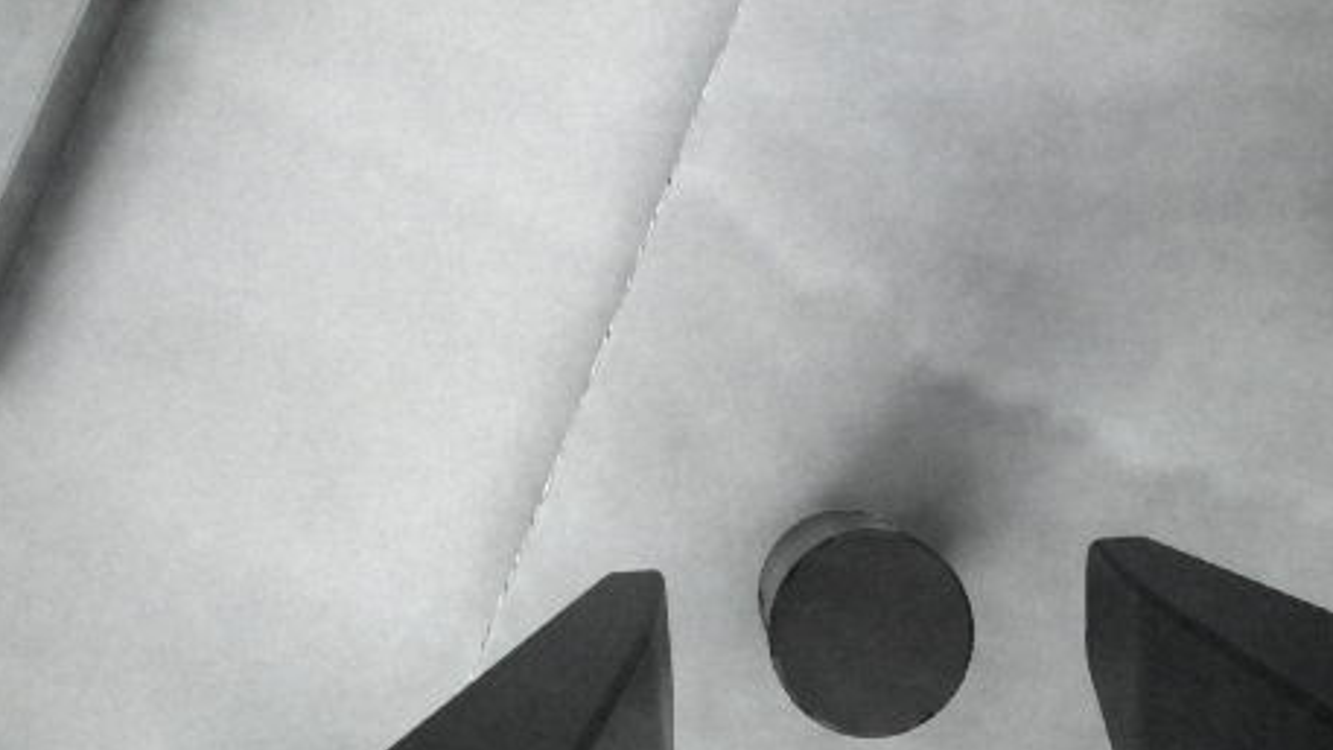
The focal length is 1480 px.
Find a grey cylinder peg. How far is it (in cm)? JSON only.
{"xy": [894, 608], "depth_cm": 11.4}
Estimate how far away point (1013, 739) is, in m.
0.15
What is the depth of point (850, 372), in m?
0.15
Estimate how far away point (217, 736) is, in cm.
15.9
